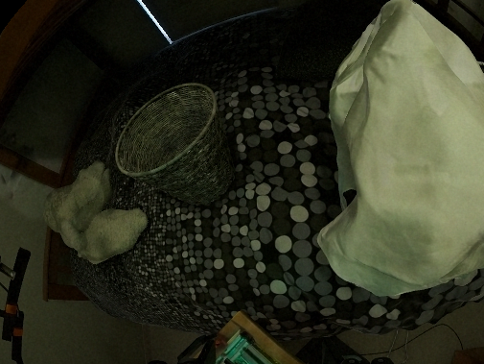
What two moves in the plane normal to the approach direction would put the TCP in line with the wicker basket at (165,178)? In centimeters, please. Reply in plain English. Adjust 20.7 centimeters left and 21.0 centimeters up.
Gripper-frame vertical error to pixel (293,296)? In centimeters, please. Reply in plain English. You'd move 6.3 centimeters down.
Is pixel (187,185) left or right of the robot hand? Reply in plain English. Left, judging by the image.
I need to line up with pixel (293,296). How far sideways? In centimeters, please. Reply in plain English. Estimate: 7.6 centimeters right.
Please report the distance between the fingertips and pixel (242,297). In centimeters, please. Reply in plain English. About 42.6 centimeters.
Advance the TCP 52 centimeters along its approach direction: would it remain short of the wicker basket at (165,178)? no
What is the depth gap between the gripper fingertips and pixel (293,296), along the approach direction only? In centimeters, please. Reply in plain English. 37.5 centimeters ahead.
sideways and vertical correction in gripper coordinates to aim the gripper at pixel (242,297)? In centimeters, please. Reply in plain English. It's 6.0 centimeters left and 7.7 centimeters down.
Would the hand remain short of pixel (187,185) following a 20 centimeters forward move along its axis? yes
